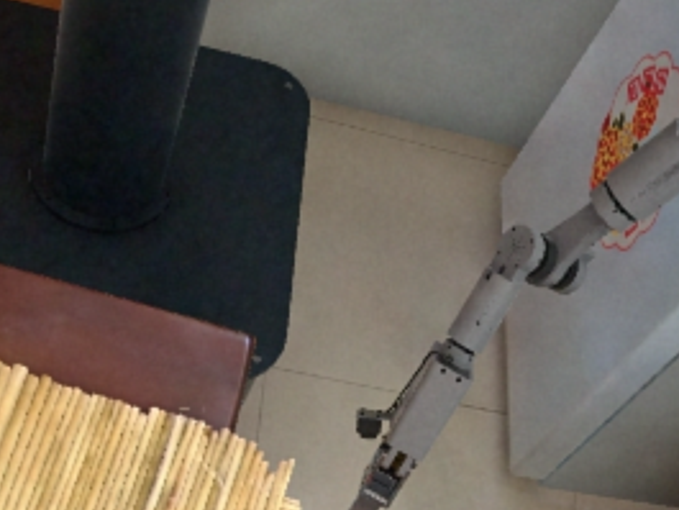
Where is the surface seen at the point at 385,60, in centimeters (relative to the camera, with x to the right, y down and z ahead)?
(7.9, -32.6, 199.7)

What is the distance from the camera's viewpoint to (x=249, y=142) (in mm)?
1680

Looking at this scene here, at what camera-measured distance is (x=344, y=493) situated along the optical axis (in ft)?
5.594

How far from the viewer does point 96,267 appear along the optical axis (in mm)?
1508

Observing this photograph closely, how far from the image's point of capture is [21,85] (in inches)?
64.05

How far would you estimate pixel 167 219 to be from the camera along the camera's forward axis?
5.169ft

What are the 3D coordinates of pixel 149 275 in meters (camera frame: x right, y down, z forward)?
(-0.238, 0.026, 1.523)

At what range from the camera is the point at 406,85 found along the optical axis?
2.046 m

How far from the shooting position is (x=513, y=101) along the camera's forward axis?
205.8 cm

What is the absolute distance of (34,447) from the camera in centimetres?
114.3

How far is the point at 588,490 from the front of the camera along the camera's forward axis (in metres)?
1.799
